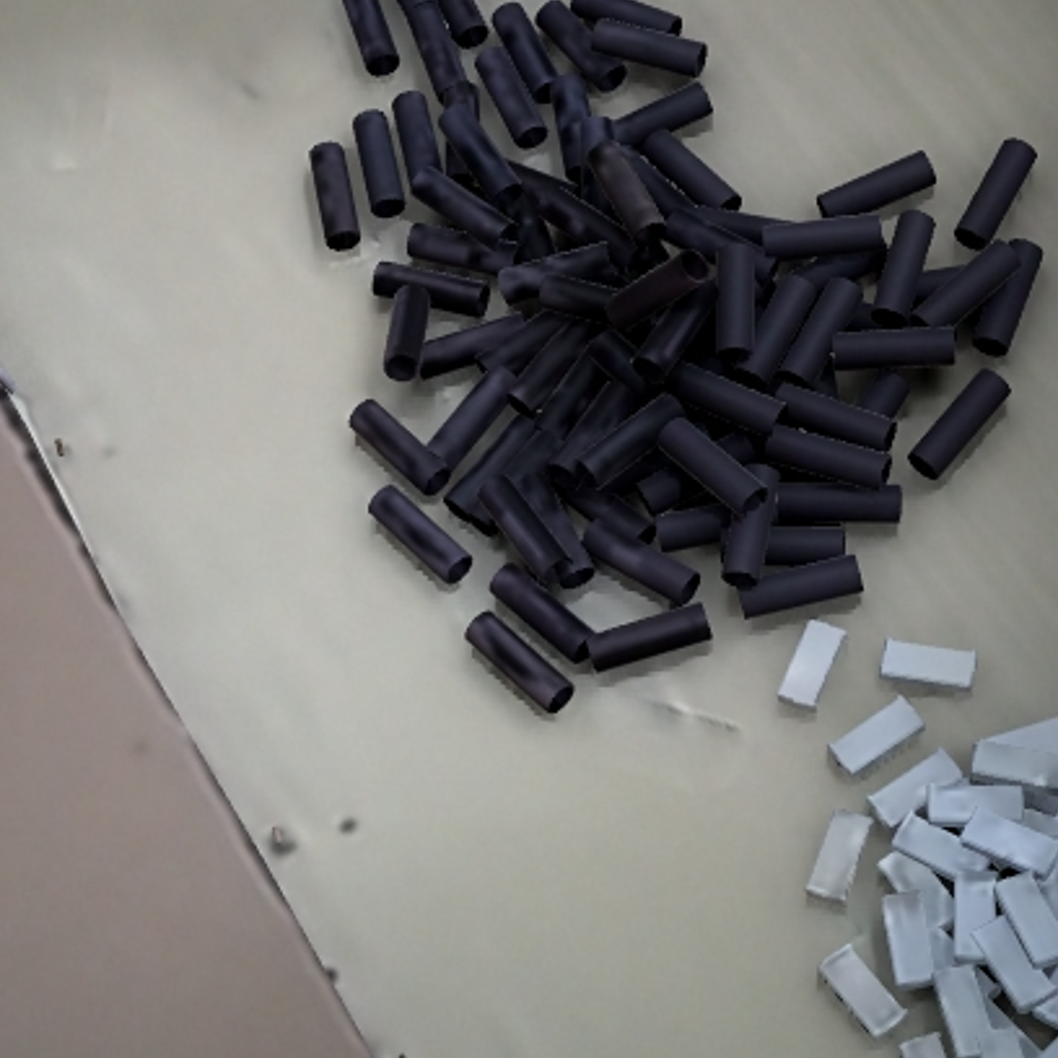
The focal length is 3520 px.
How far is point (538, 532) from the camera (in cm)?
59.1
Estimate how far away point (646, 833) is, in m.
0.573
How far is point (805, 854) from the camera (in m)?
0.565
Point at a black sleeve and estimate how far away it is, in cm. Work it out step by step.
Pixel: (551, 691)
Opposite edges: (472, 620), (567, 704)
Size in pixels = sqrt((567 - 472)**2 + (704 - 620)**2) = 127 px
Physical size ~ 2.1 cm
Depth = focal length * physical size / size in pixels = 3520 * 2.1 / 127 = 58.2 cm
